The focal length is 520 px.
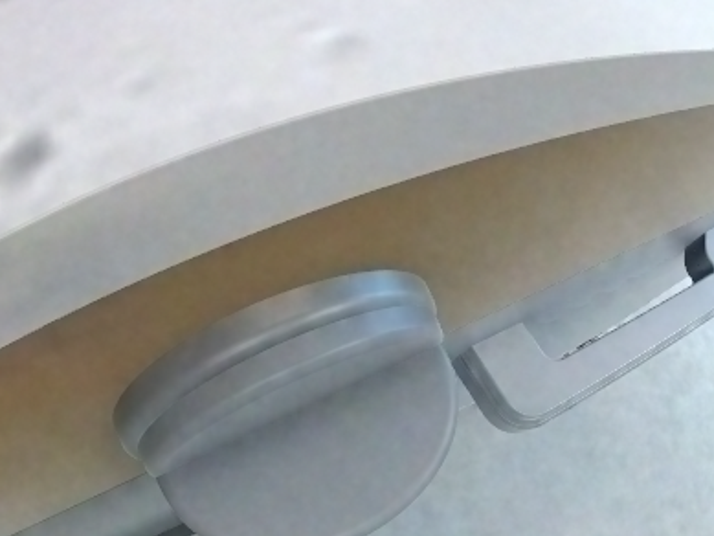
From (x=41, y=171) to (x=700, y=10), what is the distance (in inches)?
2.47

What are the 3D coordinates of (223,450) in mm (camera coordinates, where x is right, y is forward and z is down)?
(-20, 72, 26)

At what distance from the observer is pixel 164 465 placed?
0.07 meters

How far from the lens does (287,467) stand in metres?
0.07

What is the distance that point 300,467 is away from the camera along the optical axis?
7.1 cm

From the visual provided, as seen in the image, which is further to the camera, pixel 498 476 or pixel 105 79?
pixel 498 476

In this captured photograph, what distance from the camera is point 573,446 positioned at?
61.1cm

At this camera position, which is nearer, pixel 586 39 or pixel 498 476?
pixel 586 39

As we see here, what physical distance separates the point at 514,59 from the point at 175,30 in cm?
2.4

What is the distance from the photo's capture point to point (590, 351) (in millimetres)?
165

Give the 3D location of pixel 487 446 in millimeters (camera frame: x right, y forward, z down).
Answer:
(157, 607, 223)

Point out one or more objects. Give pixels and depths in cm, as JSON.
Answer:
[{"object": "panel knob", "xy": [259, 469], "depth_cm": 7.1}]

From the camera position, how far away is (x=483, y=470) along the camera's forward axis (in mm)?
593

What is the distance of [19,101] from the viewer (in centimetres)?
3.0

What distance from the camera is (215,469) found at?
0.231 ft

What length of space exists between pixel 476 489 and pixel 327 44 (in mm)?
634

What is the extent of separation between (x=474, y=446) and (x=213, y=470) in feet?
1.94
